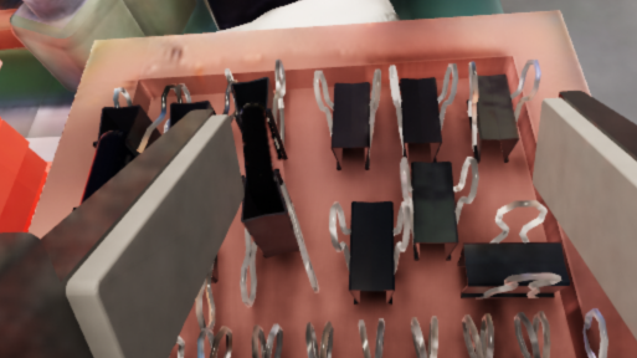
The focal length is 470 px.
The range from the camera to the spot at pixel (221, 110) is 0.220 m.
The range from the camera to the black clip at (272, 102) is 0.185 m.
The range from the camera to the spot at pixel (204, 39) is 0.228 m.
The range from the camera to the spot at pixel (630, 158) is 0.057 m.
